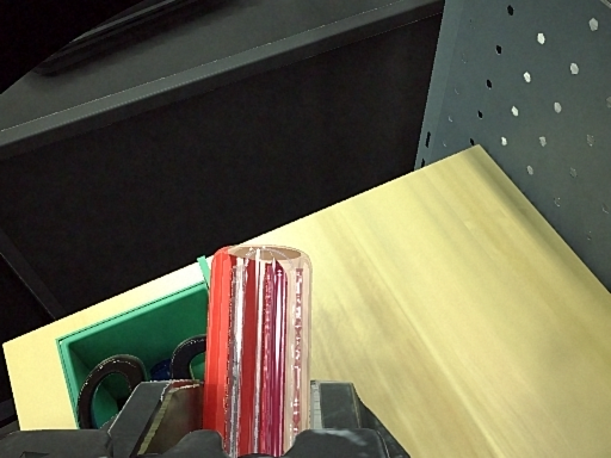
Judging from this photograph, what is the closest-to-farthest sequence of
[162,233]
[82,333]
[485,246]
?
[82,333] < [485,246] < [162,233]

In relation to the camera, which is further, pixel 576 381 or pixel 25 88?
pixel 25 88

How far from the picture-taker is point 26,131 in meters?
0.56

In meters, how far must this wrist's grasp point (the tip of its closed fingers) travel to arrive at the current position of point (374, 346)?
0.17

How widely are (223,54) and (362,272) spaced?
0.37 meters

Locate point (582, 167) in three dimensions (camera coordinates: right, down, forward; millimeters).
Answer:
(139, -31, 303)

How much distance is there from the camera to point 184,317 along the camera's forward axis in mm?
254

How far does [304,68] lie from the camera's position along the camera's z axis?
2.122 feet

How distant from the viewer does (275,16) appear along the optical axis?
64.8cm

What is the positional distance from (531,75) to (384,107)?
1.489 feet

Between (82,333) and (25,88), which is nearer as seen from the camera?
(82,333)

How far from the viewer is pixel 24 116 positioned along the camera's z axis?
0.57 m

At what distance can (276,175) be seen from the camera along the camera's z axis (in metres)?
0.77

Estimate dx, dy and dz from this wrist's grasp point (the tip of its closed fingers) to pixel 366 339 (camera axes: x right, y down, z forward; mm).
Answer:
(41, 20, 169)

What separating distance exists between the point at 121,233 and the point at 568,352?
54.8cm

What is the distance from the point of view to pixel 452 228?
0.34 meters

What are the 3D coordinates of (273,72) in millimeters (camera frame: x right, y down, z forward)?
(-33, -164, 631)

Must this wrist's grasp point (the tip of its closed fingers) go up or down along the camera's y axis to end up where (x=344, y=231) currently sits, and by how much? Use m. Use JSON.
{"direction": "up", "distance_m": 0.034}

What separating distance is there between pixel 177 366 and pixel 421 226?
0.18 metres

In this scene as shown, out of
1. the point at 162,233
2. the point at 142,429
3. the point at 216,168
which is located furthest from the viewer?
the point at 162,233

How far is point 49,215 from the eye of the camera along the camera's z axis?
2.111 feet

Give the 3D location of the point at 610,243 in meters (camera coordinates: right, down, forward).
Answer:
(0.155, 0.008, 0.305)

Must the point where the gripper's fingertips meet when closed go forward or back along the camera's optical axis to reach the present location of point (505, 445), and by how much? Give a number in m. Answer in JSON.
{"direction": "forward", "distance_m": 0.138}

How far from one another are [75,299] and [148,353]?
562 millimetres

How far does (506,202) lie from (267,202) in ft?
1.58

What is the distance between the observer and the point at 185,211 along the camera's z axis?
74.0 cm

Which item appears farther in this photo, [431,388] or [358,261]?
[358,261]
